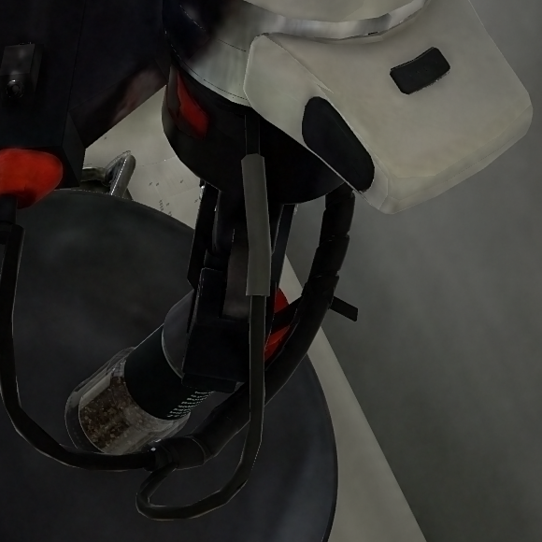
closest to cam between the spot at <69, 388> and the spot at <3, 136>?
The spot at <3, 136>.
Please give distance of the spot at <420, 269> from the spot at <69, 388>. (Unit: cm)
Approx. 21.6 cm.
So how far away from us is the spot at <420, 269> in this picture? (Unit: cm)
Approx. 108.1 cm.
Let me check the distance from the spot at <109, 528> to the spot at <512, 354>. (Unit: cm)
Approx. 22.9 cm.
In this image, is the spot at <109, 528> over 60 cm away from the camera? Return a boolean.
True
